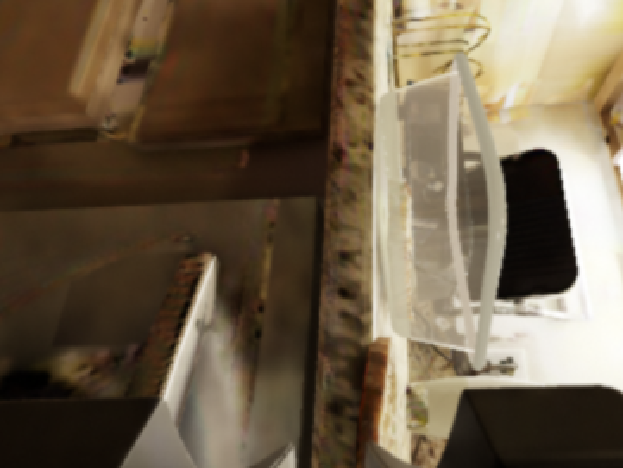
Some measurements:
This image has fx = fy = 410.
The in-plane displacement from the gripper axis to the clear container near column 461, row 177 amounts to 63 millimeters right and 77 millimeters up.
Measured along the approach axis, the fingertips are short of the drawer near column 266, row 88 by 234 millimeters.
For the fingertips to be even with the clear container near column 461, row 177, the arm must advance 80 millimeters.
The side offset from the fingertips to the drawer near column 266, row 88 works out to 49 millimeters left.
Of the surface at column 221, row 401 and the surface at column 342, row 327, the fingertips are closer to the surface at column 342, row 327.
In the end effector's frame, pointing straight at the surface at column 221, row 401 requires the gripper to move down.
